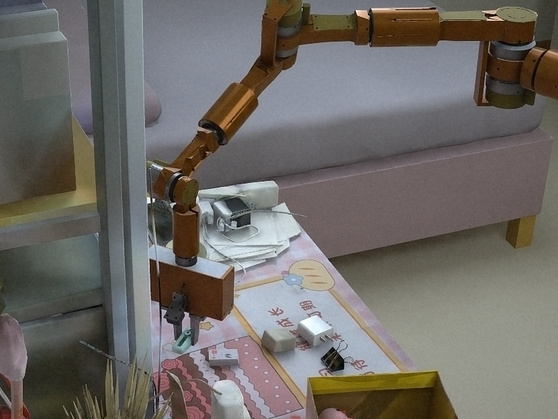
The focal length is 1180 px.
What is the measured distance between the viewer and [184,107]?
321.9 centimetres

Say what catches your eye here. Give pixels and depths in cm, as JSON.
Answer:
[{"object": "black binder clip", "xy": [332, 358], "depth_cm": 204.2}, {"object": "white charger plug", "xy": [317, 332], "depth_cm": 208.3}]

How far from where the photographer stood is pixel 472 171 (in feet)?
11.458

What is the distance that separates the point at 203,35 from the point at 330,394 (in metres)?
2.010

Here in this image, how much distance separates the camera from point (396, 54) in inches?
141.13

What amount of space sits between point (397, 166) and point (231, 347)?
1406 mm

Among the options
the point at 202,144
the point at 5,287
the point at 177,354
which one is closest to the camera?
the point at 5,287

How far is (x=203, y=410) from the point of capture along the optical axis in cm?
193.3

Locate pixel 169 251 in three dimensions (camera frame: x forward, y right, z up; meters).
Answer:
(1.962, -0.181, -0.070)

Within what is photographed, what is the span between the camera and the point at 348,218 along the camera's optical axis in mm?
3388

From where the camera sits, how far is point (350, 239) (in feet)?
11.255

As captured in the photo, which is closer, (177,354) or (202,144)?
(202,144)

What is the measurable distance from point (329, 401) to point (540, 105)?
1.886 meters

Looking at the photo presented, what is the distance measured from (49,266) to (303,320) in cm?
81.8

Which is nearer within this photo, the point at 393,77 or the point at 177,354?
the point at 177,354

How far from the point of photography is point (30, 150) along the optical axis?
4.165ft

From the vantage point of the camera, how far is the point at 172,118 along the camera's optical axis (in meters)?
3.146

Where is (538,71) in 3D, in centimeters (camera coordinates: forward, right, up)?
(199.7, 43.9, 23.3)
